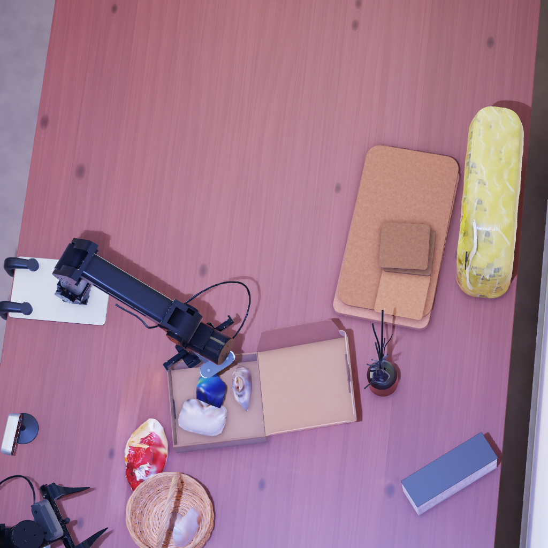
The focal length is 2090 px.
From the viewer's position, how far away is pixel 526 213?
5.319 metres

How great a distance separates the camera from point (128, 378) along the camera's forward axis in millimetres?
4518

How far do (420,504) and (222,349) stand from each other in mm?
521

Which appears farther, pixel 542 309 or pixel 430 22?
pixel 542 309

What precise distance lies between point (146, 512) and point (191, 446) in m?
0.172

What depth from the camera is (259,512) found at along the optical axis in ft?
14.475

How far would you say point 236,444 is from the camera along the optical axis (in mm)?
4439

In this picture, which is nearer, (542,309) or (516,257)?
(516,257)

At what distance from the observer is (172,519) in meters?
4.415

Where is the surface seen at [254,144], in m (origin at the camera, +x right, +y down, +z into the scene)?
(-0.043, -0.287, 4.641)

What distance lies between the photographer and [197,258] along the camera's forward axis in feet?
15.026

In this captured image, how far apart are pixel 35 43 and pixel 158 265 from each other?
47.75 inches

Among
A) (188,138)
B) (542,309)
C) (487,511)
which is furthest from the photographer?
(542,309)

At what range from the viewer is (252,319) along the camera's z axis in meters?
4.530

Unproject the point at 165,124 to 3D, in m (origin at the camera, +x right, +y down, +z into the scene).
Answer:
(-0.242, -0.333, 4.673)

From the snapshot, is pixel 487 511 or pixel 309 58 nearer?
pixel 487 511

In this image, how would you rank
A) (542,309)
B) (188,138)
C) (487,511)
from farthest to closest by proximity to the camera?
(542,309)
(188,138)
(487,511)

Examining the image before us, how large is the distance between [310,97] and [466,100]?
34.6 cm

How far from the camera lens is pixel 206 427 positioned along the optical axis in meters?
4.439

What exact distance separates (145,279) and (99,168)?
28.0cm

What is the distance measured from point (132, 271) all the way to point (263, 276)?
0.942 feet

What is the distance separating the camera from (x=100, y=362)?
453.4 cm

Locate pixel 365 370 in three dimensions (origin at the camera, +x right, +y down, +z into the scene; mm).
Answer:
(196, 206, 4477)
